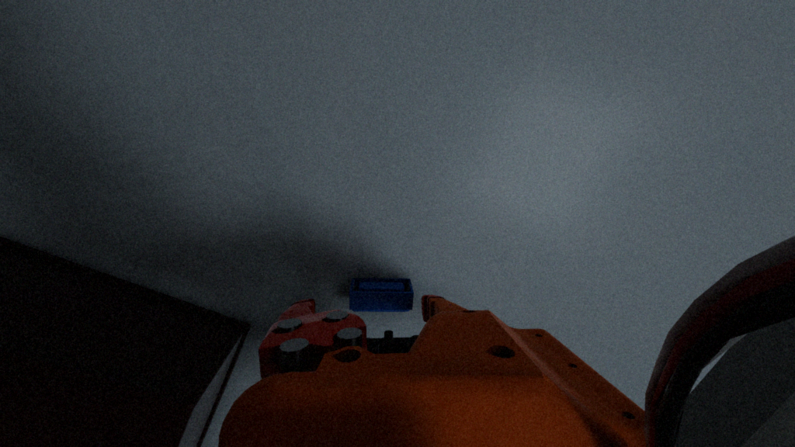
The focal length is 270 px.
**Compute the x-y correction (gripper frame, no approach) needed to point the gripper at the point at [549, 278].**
8.9 centimetres to the right and 0.8 centimetres up

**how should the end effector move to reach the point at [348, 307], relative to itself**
2.7 centimetres to the left, 0.8 centimetres down and 1.5 centimetres forward

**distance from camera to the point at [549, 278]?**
15.5 centimetres

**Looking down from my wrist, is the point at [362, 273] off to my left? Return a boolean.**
true

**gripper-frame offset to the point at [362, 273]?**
1.8 centimetres to the left, 1.2 centimetres up and 1.1 centimetres forward

